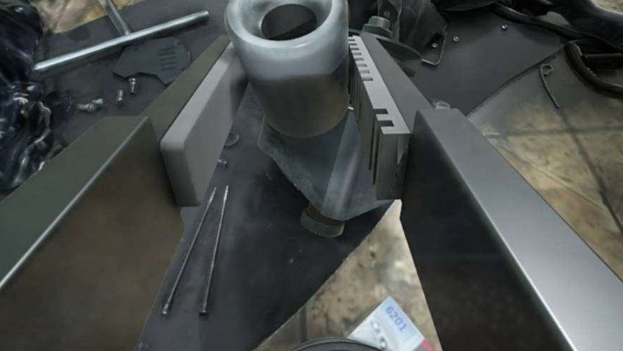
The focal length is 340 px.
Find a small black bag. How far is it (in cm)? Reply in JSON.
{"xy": [45, 113], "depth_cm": 31.5}
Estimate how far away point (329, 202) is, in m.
0.184
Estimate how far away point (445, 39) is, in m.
0.427
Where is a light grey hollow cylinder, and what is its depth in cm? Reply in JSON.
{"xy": [309, 18], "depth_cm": 8.2}
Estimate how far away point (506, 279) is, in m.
0.024
